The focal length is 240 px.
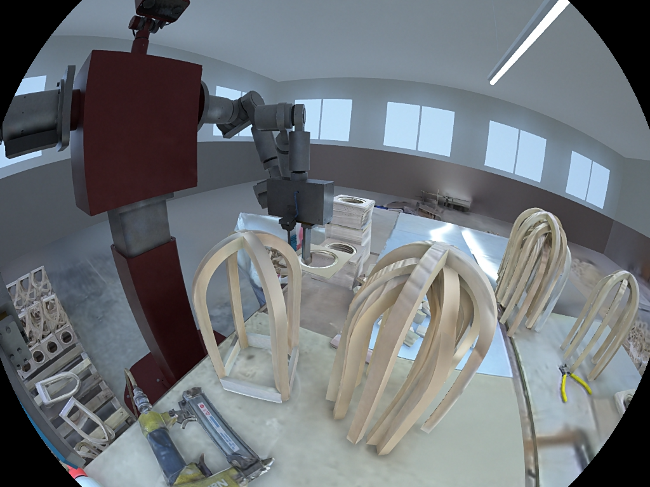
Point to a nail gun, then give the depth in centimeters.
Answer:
[234,454], 20.2 centimeters

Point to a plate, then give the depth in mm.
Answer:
(339,264), 507 mm

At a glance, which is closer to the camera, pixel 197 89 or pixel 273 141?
pixel 197 89

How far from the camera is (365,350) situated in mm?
306

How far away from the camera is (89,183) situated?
24.3 cm

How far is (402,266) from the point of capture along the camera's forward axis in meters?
0.215

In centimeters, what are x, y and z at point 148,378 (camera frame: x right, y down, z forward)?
(-64.3, 49.5, 59.7)

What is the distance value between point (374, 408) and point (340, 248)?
0.541 metres

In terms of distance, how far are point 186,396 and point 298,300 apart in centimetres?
24.3

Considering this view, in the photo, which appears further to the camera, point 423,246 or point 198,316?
point 198,316

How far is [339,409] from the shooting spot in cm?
27.7

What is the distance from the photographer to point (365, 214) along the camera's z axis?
0.708 m

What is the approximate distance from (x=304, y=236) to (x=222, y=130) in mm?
467

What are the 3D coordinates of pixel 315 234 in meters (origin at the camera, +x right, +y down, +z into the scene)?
(-0.046, -0.040, 1.117)

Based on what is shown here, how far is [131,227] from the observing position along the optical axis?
1.189 feet

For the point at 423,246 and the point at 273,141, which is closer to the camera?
the point at 423,246

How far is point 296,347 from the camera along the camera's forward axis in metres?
0.391

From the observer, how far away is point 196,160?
45.8 centimetres

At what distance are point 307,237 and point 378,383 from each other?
369mm
